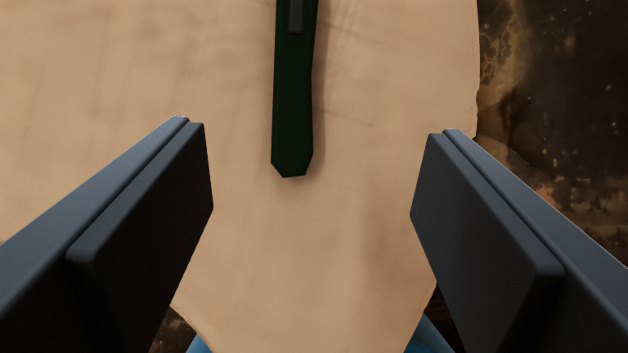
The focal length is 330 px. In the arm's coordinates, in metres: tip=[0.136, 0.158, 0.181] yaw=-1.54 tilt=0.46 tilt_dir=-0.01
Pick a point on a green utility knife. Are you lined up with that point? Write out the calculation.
Green utility knife: pixel (298, 28)
Spot straight below the gripper: (306, 163)
Gap right in the picture ≈ -0.007 m
Gap up in the picture ≈ 0.068 m
Picture right, in the arm's axes = (cos(yaw), sin(yaw)) = (cos(-1.54), sin(-1.54)) = (0.031, -1.000)
Picture up, in the arm's axes = (-sin(yaw), cos(yaw)) = (1.000, 0.031)
Move = gap right × picture right + gap up × picture up = -0.007 × (0.031, -1.000) + 0.068 × (1.000, 0.031) = (0.068, 0.009) m
Goal = tip + move = (0.136, 0.158) + (0.068, 0.009) = (0.204, 0.167) m
Length of the move = √(0.068² + 0.009²) = 0.069 m
Lined up (within 0.02 m)? 0.069 ≥ 0.02, so no
